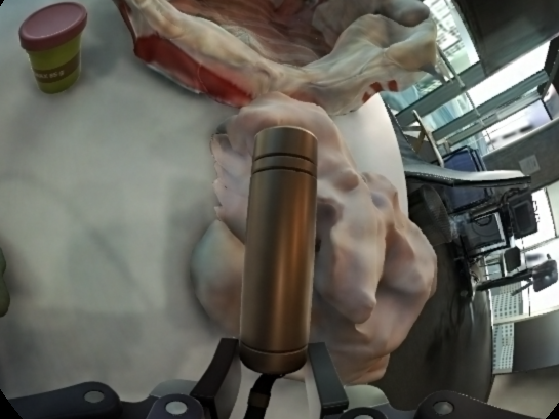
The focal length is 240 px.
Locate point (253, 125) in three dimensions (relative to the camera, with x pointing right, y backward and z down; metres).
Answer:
(-0.015, -0.130, -0.049)

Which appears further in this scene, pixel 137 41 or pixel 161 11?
pixel 137 41

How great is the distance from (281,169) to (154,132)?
4.59 inches

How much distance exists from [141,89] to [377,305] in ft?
0.75

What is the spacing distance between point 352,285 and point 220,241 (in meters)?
0.08

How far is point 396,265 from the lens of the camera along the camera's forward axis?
0.443 feet

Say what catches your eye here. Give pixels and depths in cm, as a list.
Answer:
- metal cylinder (274,213): 7.5 cm

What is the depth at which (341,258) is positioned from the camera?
10.5 cm

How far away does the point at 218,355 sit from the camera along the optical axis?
6.7cm

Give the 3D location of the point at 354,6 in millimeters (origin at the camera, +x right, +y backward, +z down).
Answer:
(92, -203, -248)

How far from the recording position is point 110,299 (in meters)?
0.10

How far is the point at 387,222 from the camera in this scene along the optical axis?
0.415ft

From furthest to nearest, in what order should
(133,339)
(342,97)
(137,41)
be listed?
(342,97) > (137,41) > (133,339)

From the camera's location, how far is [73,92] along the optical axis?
11.1 centimetres

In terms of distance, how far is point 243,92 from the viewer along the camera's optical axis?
0.17 m

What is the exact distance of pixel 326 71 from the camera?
0.18 meters

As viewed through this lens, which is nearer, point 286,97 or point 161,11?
point 161,11

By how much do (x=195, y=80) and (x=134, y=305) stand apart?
0.16 metres
